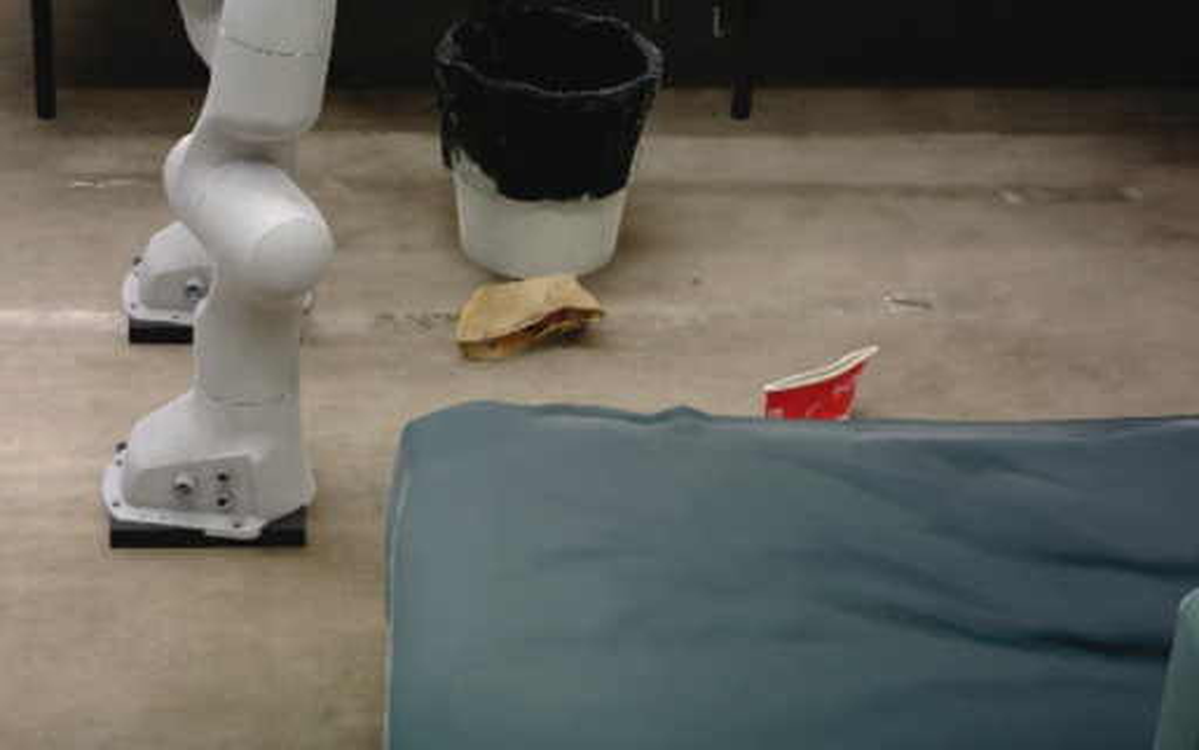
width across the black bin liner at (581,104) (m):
0.27
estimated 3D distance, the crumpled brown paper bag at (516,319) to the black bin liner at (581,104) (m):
0.27
